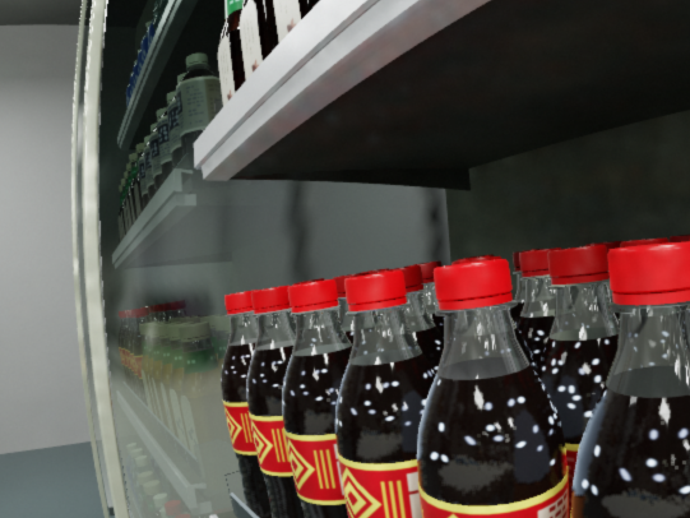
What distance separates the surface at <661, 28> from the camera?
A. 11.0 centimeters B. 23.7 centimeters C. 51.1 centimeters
B
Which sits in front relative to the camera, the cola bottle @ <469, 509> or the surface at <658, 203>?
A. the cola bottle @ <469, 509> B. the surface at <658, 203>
A
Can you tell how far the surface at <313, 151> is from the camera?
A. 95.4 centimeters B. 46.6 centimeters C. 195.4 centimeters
B
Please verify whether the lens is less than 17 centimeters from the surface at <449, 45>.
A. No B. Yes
A
